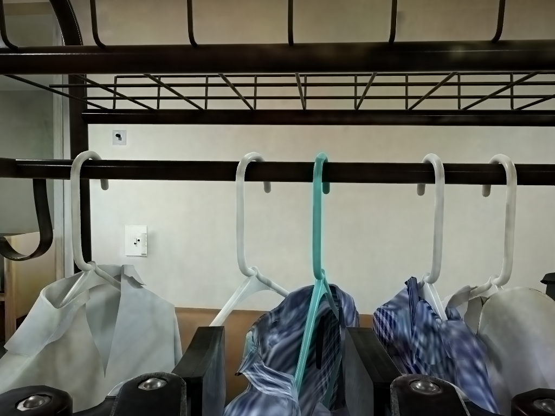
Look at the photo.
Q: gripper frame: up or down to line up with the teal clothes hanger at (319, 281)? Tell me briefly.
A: It's down in the gripper's frame.
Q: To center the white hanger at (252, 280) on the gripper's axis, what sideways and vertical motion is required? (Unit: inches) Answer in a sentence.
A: Move the gripper 0.9 in to the left and 0.9 in down.
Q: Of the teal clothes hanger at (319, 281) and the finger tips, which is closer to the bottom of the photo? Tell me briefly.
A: The finger tips are nearer the bottom of the photo than the teal clothes hanger at (319, 281).
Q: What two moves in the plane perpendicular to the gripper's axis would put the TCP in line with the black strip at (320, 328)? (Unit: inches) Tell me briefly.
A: You'd move 1.9 in to the right and 4.1 in down.
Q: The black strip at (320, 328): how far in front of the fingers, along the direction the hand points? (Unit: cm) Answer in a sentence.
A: Along where the gripper points, the separation between its tips and the black strip at (320, 328) is 36.4 cm.
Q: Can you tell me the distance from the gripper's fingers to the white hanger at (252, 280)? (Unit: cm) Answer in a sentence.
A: The white hanger at (252, 280) is located 23.5 cm from the end effector's fingertips.
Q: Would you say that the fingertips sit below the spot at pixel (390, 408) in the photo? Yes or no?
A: No.
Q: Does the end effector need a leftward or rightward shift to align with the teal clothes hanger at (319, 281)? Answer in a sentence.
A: The teal clothes hanger at (319, 281) is positioned to the gripper's right.
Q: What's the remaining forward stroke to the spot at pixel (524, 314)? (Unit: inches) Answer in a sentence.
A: Looking down the gripper's axis, the fingertips are behind the spot at pixel (524, 314) by 5.9 in.
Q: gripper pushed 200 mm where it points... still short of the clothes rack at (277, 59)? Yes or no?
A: no
